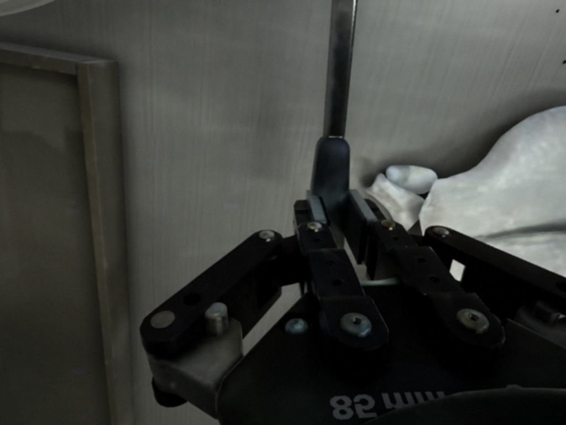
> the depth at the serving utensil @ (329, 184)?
roughly 153mm
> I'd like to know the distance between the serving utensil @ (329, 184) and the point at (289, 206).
roughly 82mm
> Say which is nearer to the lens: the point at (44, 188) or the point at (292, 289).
the point at (44, 188)
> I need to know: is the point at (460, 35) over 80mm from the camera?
yes
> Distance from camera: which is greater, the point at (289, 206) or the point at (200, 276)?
the point at (289, 206)
